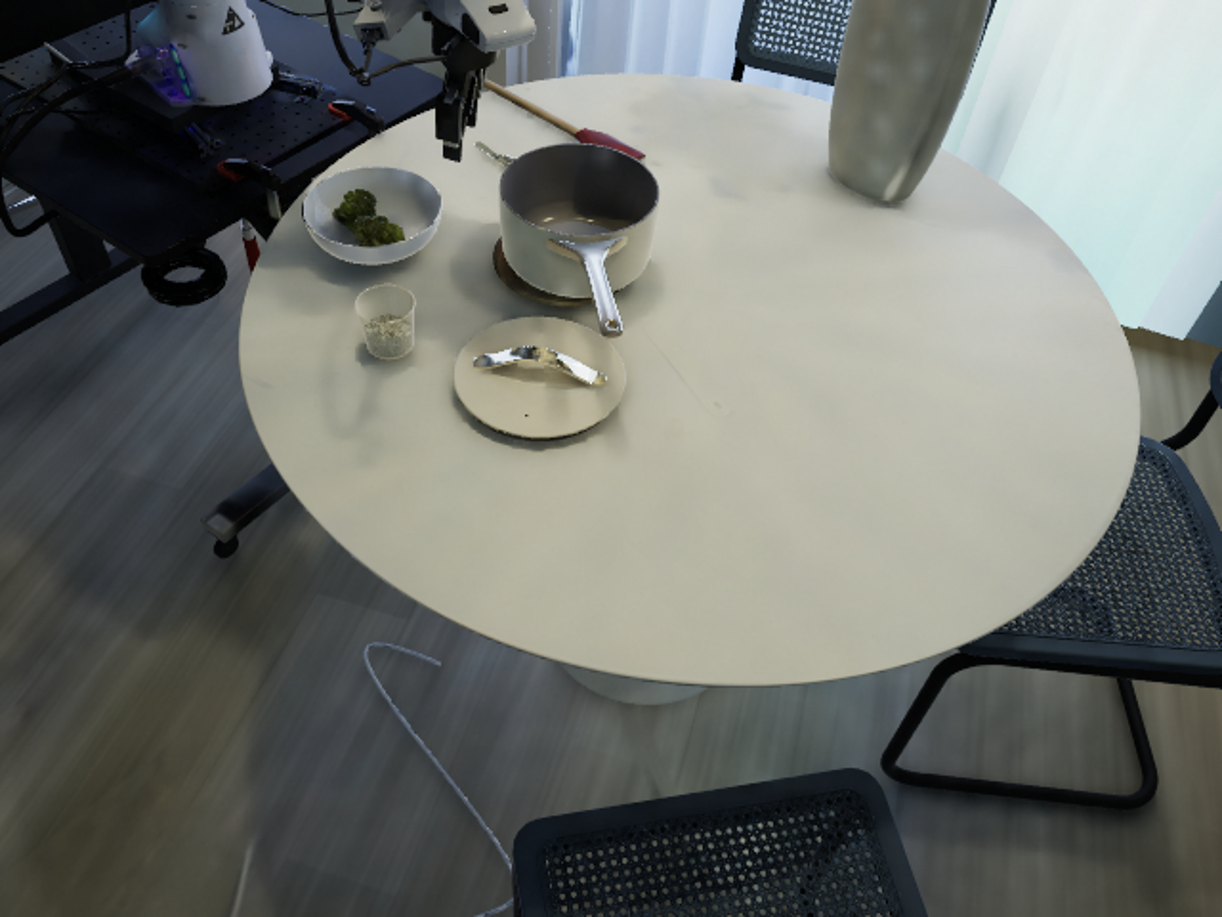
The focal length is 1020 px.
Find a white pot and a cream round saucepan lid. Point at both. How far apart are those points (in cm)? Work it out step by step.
White pot: at (547, 232), depth ≈ 120.6 cm
Cream round saucepan lid: at (541, 392), depth ≈ 117.5 cm
Offset across the image ≈ 19.1 cm
Depth offset = 120.6 − 117.5 = 3.1 cm
Distance = √(offset across the image² + depth offset²) = √(19.1² + 3.1²) = 19.3 cm
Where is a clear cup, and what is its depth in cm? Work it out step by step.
Pixel: (394, 344)
Edge pixels: (385, 285), (385, 358)
Apparent size = 358 − 285 = 73 px
Real size ≈ 8.8 cm
Distance = focal length × real size / apparent size = 1020 × 8.8 / 73 = 123.0 cm
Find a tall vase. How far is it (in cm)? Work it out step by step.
Pixel: (913, 113)
Edge pixels: (836, 76), (958, 106)
Apparent size = √((958 − 836)² + (106 − 76)²) = 126 px
Real size ≈ 17.6 cm
Distance = focal length × real size / apparent size = 1020 × 17.6 / 126 = 142.5 cm
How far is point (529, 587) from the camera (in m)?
1.021
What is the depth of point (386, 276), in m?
1.322
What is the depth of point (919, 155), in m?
1.420
